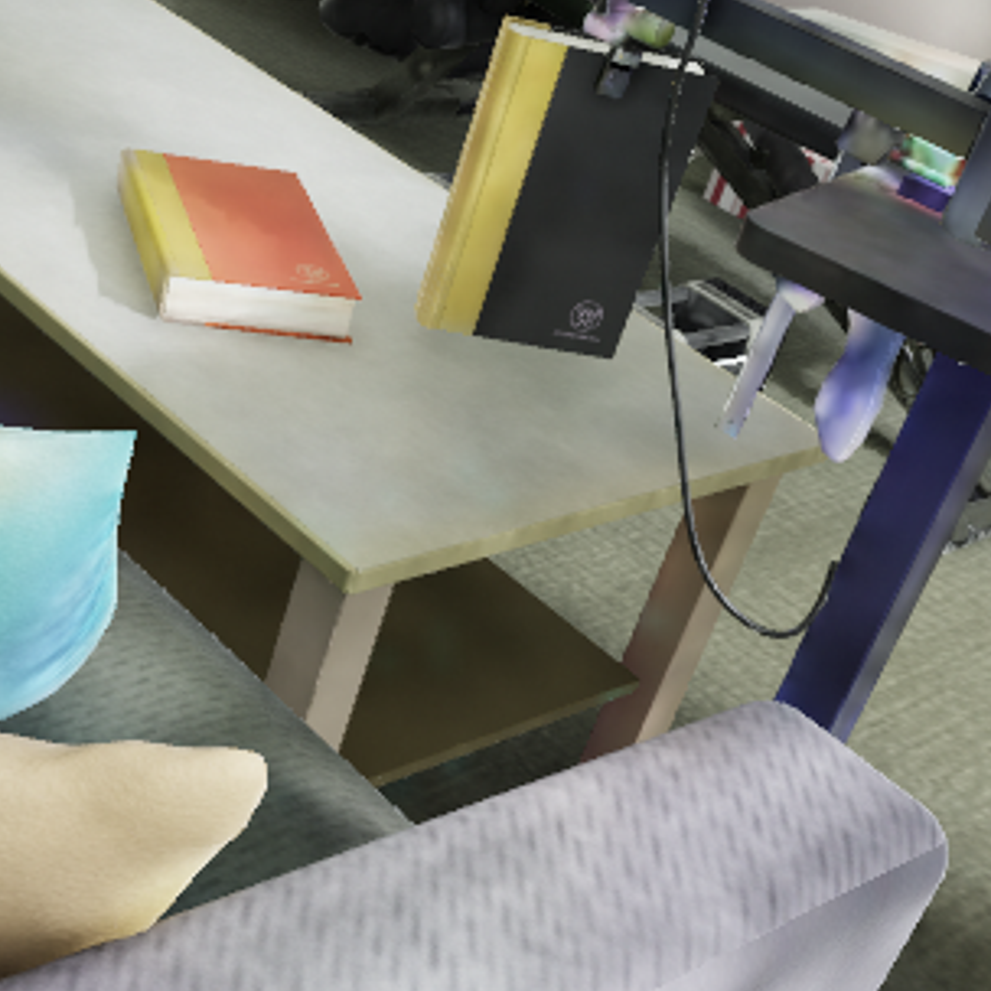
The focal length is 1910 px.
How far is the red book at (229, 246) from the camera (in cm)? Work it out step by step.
Real span ~ 17.6 cm
Endpoints: (130, 232), (342, 262)
Span in the image = sqrt((342 - 130)**2 + (262 - 232)**2) = 214 px
Depth = focal length * real span / span in the image = 1910 * 17.6 / 214 = 157.1 cm
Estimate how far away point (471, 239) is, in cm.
147.5
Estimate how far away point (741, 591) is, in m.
2.253
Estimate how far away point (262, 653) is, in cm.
159.7
